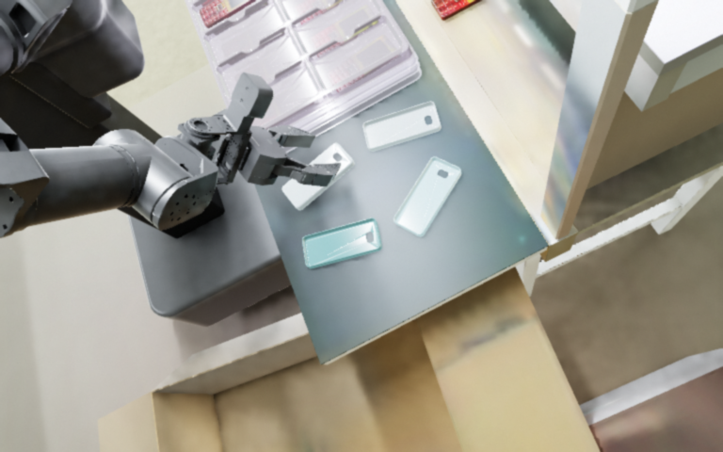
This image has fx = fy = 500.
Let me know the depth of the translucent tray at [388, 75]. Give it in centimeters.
90.0
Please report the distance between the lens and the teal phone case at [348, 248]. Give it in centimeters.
86.3
